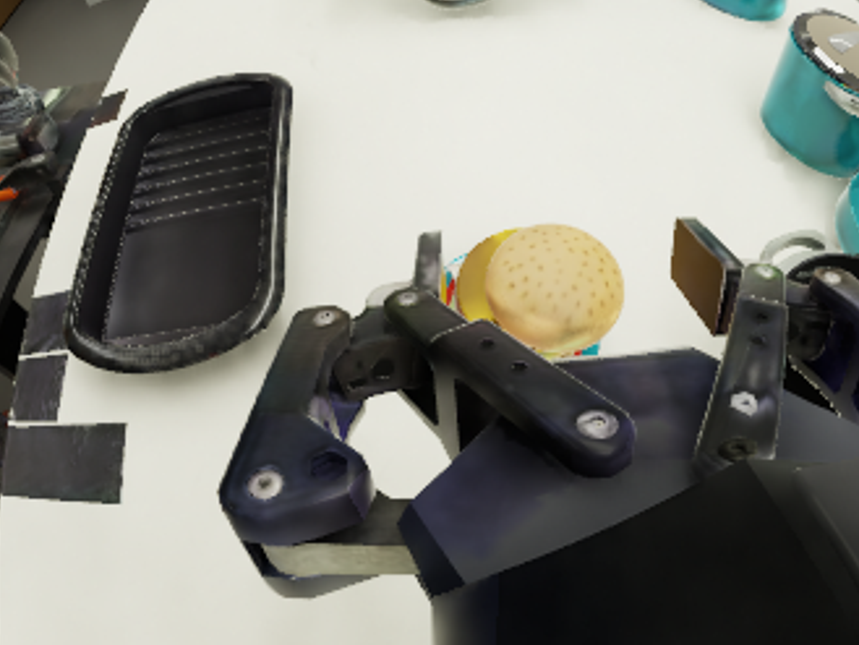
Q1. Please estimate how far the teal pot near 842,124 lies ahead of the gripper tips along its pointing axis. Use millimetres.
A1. 156 millimetres

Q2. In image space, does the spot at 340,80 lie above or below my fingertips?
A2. above

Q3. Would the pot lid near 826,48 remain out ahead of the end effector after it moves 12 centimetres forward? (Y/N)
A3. Y

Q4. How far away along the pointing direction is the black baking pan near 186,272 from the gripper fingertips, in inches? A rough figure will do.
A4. 5 inches

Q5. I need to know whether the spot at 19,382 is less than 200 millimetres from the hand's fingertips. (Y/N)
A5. N

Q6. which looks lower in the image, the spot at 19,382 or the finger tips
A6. the spot at 19,382

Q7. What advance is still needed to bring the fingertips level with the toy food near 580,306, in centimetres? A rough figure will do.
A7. 4 centimetres

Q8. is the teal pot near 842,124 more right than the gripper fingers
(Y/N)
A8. Y

